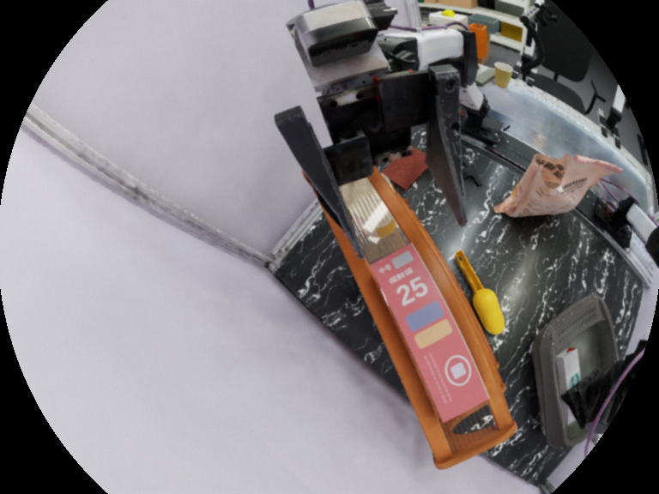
Input: I'm trying to figure out if the yellow scoop near (486, 298) or the yellow-tan cup near (501, 74) is closer to the camera. Which? Answer in a sentence.
Output: Pretty sure it's the yellow scoop.
Input: Is it the point at (491, 132) or the point at (244, 123) that's closer to the camera? Tell me briefly.
Output: the point at (244, 123)
Input: From where this photo was taken, how far away is the point at (565, 259)? Tell me briefly.
Output: Around 38.8 cm.
Input: How much distance lies between the yellow-tan cup near (501, 74) and the yellow scoop near (486, 298), point to point? Tell me briefly.
Output: 91.3 cm or so.
Input: Say the depth of the point at (534, 129). Answer in a sentence.
Output: The point at (534, 129) sits about 52.2 cm away.
Input: Check whether the distance from the camera to the point at (151, 96) exceeds 58 cm. Write 1 for yes and 0 for no.
Output: 0
